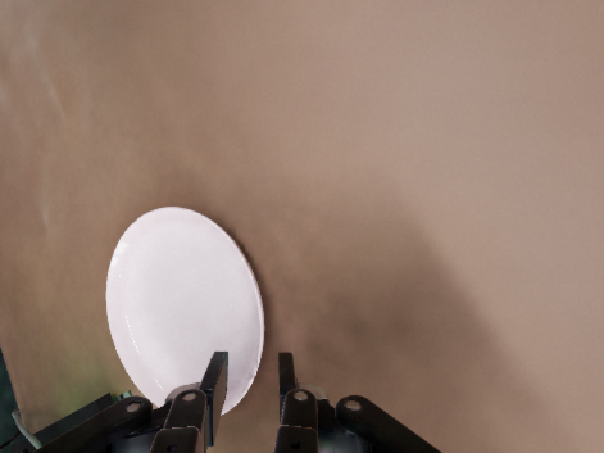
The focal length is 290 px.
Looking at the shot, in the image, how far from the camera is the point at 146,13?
0.900 ft

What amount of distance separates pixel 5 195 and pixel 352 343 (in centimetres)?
53.2

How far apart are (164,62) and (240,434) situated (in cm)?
34.6

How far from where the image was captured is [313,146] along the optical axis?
0.214m

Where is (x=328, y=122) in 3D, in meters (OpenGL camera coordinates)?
(0.018, 0.074, -0.210)

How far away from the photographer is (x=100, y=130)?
0.307m

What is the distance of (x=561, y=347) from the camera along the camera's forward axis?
0.167 m

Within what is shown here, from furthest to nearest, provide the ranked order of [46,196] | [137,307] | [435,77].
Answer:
[46,196] > [137,307] > [435,77]

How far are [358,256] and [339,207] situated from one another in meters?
0.036

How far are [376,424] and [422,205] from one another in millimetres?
132

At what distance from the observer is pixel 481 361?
0.180 meters

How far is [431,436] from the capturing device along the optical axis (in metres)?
0.191

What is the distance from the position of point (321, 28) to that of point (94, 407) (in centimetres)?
41.8

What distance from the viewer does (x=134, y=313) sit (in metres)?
0.288

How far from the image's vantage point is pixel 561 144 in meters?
0.164

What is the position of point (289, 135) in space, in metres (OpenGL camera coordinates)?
(-0.011, 0.069, -0.221)

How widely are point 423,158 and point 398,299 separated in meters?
0.091

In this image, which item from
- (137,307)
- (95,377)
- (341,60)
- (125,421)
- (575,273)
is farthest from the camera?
(95,377)

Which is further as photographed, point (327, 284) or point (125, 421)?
point (327, 284)

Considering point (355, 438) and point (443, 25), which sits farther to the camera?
point (443, 25)

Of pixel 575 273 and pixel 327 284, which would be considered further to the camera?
pixel 327 284

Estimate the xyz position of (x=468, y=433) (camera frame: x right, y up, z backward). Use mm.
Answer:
(99, -124, -184)

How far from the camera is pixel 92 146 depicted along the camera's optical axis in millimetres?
313
